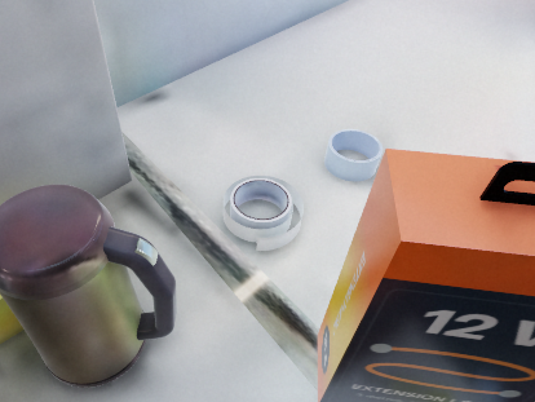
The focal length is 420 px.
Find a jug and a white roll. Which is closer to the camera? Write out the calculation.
Jug: pixel (113, 332), depth ≈ 44.7 cm
White roll: pixel (283, 198), depth ≈ 66.8 cm
Depths: 44.7 < 66.8
Closer: jug
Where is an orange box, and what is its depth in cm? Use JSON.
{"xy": [456, 322], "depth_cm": 18.5}
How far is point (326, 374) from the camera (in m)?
0.27
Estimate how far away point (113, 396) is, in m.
0.49
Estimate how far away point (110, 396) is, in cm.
49.3
